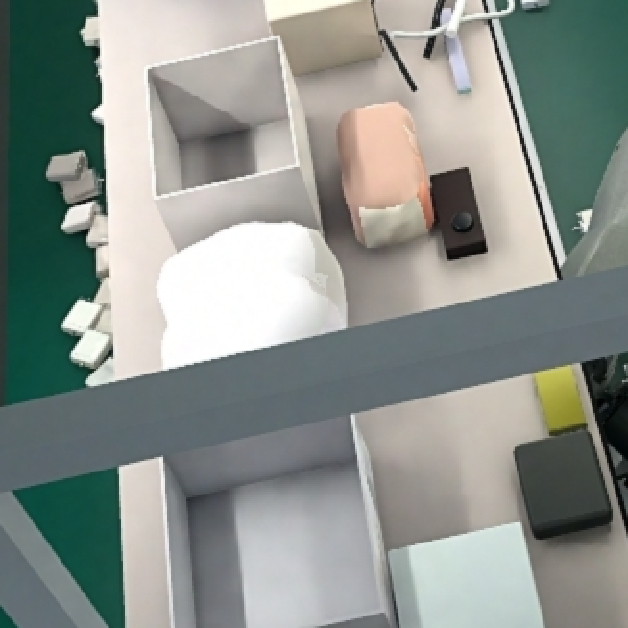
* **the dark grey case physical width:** 0.07 m
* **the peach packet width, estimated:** 0.08 m
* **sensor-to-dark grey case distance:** 1.33 m
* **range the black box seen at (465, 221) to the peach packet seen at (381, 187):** 0.09 m
